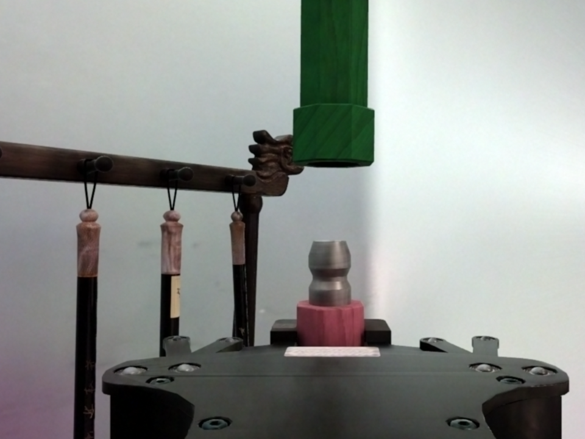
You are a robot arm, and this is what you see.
> Is the thick green cylinder seen at (339, 97) more in the foreground than the black hanging brush seen at (172, 314)?
(a) No
(b) Yes
(b) Yes
> Report the depth value at the spot at (170, 239).
(a) 18.5 inches
(b) 9.8 inches
(b) 9.8 inches
> How far is the spot at (462, 433) from me, looking through this camera?
(a) 1.0 inches
(b) 0.6 inches
(c) 1.7 inches
(d) 2.8 inches
(d) 2.8 inches
> Give an estimate of the distance between the thick green cylinder seen at (339, 97) and the black hanging brush seen at (172, 314).
(a) 2.6 inches
(b) 5.7 inches
(b) 5.7 inches
> the depth at the spot at (365, 61)?
(a) 11.8 inches
(b) 23.3 inches
(c) 6.0 inches
(d) 3.0 inches
(c) 6.0 inches
> Work out how far the spot at (279, 367) is from the camera's viewpoint.
(a) 4.1 inches
(b) 7.8 inches
(a) 4.1 inches
> Any idea how far the spot at (326, 393) is from the spot at (462, 433)?
(a) 1.7 inches
(b) 1.0 inches
(b) 1.0 inches
